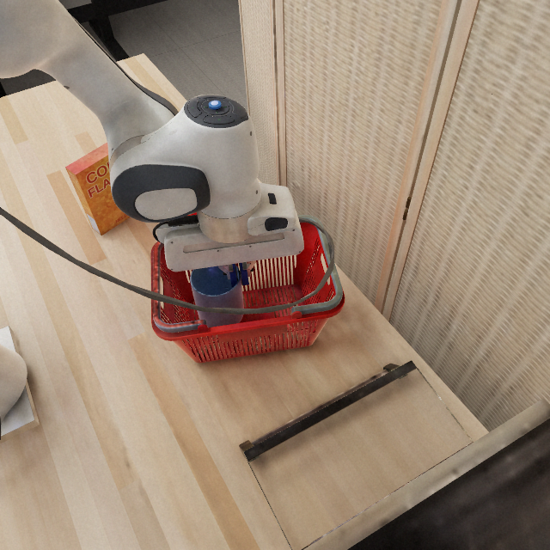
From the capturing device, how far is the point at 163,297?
20.11 inches

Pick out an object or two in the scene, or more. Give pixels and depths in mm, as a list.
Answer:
- red basket (191,330): 718 mm

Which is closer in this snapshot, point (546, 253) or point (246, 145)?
point (246, 145)

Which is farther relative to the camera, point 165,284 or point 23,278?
point 23,278

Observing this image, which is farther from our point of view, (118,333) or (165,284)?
(118,333)

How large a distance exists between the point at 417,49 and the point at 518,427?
49.5 centimetres

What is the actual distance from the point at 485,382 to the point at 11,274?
0.893 meters

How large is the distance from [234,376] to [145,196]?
0.370m

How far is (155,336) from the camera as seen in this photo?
877 mm

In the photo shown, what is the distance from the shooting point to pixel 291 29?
35.96 inches

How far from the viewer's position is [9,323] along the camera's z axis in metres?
0.905

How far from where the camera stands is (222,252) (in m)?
0.719

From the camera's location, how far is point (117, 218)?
1042 millimetres

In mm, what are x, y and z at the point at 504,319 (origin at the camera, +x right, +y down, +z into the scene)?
(339, 66, 750)

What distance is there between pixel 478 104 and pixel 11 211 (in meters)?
0.943

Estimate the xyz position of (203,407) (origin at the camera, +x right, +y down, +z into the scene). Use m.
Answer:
(-0.112, 0.208, 0.791)

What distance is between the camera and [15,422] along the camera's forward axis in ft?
2.517

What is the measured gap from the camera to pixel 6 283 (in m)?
0.965
